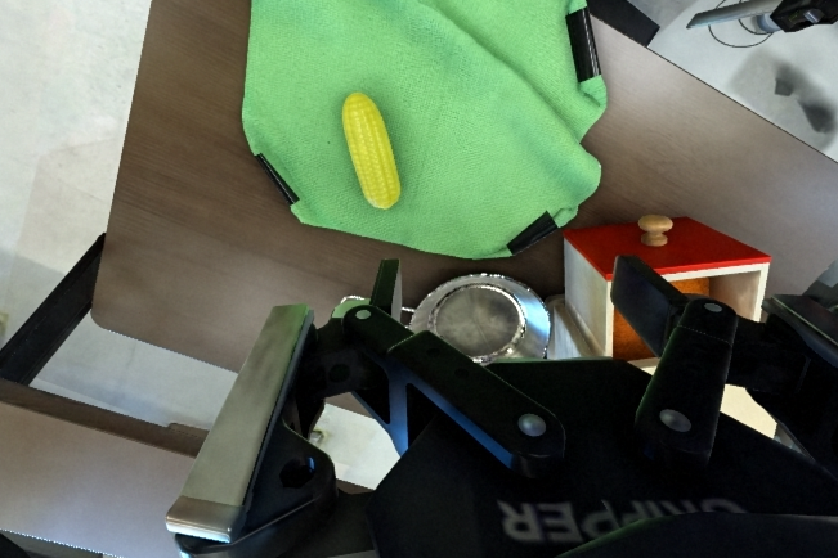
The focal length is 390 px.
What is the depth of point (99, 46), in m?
0.931
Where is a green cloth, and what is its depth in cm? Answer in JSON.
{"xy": [518, 103], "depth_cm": 30.7}
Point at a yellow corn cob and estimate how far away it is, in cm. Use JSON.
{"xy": [363, 111], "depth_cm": 28.8}
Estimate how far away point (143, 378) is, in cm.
131.2
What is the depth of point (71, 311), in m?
0.370
